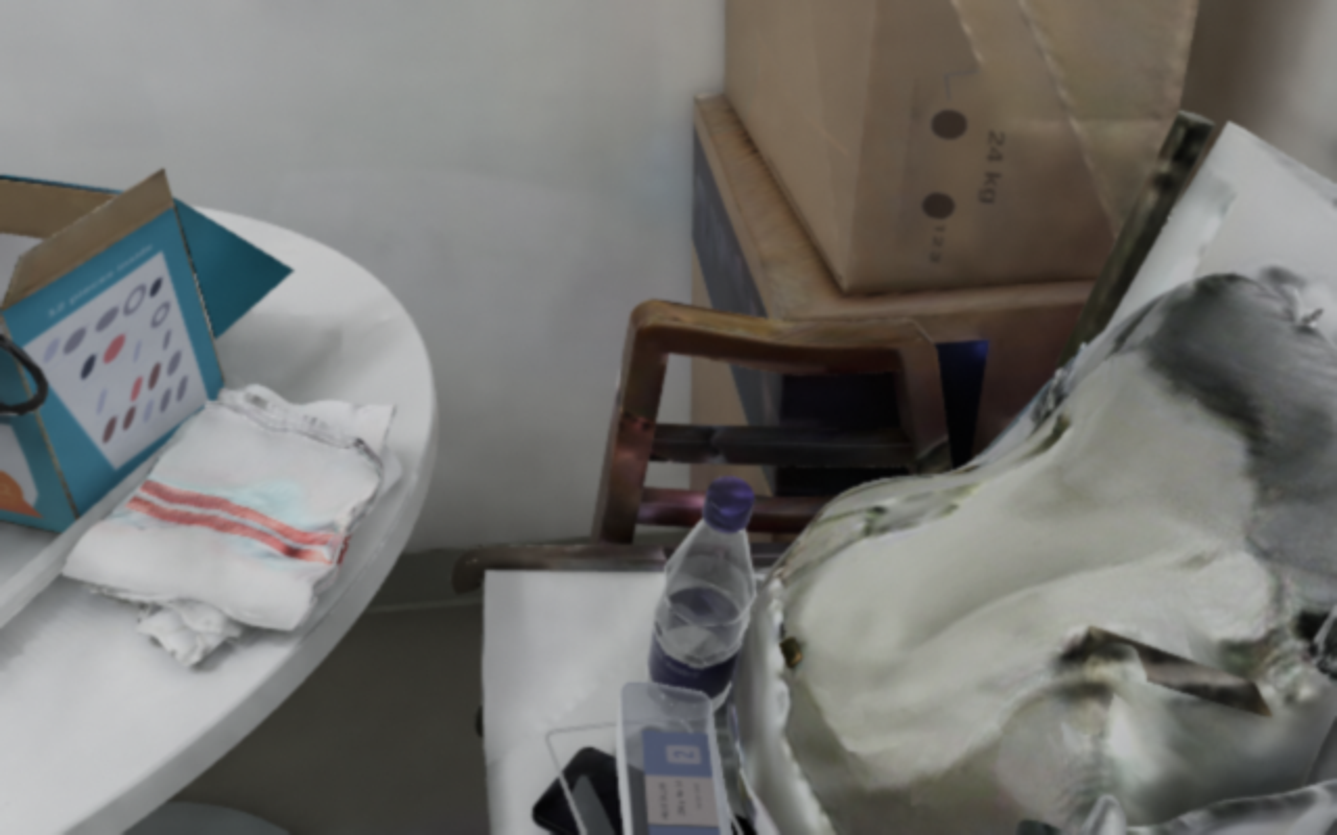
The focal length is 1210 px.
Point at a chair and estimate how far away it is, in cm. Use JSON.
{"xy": [884, 351], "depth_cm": 92.9}
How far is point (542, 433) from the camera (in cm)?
167.1
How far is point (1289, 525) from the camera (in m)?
0.631
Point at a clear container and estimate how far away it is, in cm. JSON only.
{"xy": [665, 756], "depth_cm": 74.8}
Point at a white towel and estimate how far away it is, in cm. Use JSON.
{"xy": [278, 479], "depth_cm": 75.3}
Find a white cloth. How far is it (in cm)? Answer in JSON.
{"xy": [189, 633], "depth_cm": 67.5}
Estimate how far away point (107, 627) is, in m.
0.699
